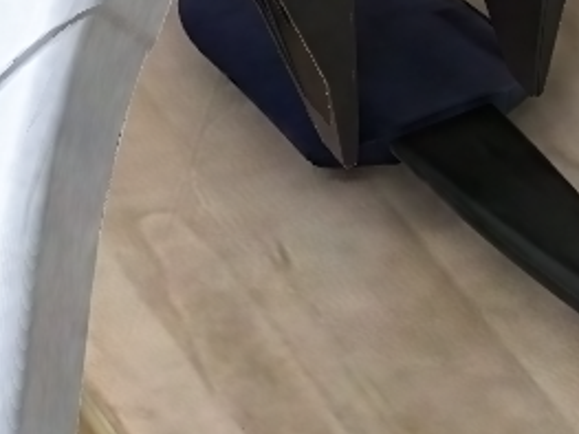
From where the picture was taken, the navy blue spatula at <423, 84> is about 1.64 m away.
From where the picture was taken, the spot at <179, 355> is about 1.58 m away.
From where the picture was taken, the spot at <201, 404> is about 1.57 m away.
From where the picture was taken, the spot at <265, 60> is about 1.66 m away.
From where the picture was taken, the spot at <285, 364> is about 1.58 m away.
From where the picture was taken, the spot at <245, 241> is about 1.62 m away.
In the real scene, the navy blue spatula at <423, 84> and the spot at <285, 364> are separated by 0.10 m, point to point.
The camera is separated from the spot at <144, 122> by 1.66 m.
